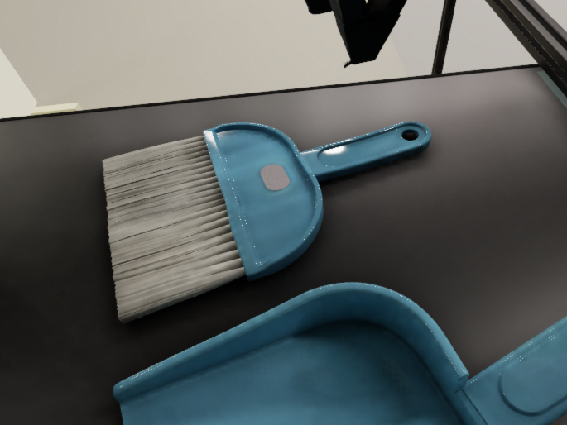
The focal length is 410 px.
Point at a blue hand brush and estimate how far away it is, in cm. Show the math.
Location: (190, 188)
Edge pixels: (109, 242), (427, 148)
Apparent size = sqrt((427 - 109)^2 + (242 - 148)^2) = 332 px
Physical size: about 19.7 cm
Distance = focal length * physical size / apparent size = 410 * 19.7 / 332 = 24.3 cm
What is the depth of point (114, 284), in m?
0.208
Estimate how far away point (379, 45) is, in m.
0.184
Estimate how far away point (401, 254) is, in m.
0.218
